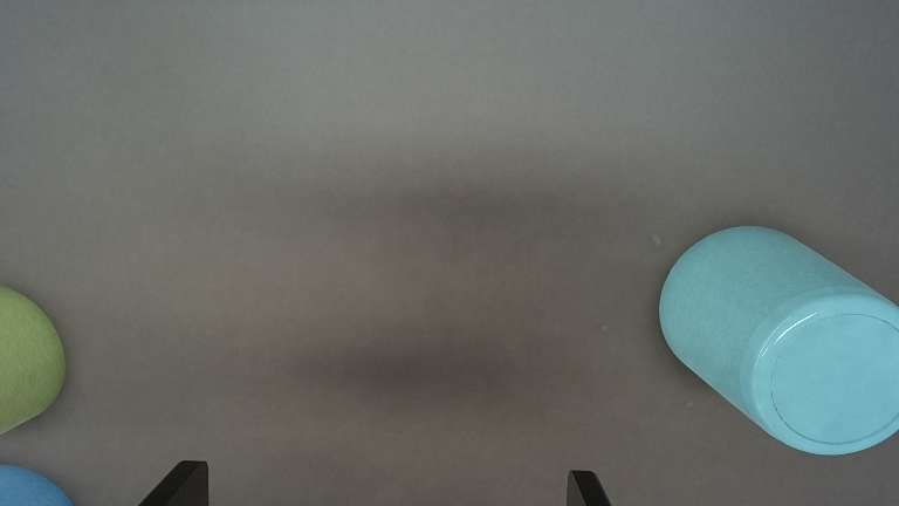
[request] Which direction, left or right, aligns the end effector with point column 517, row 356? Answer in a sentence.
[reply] The side of the gripper that point column 517, row 356 is on is the right.
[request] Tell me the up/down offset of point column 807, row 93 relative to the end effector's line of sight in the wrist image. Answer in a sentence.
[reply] In the gripper frame, point column 807, row 93's up/down displacement from the approach line is 11.4 cm up.
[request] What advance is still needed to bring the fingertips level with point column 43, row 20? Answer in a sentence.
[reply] The forward offset of point column 43, row 20 from the gripper's fingertips along the gripper's axis is 12.3 cm.
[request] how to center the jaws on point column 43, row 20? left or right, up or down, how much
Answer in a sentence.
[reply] Before approaching point column 43, row 20, the arm must first move 16.0 cm to the left and 14.6 cm up.
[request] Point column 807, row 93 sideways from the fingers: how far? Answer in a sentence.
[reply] I need to move sideways to line up with point column 807, row 93, and the move is 16.6 cm to the right.
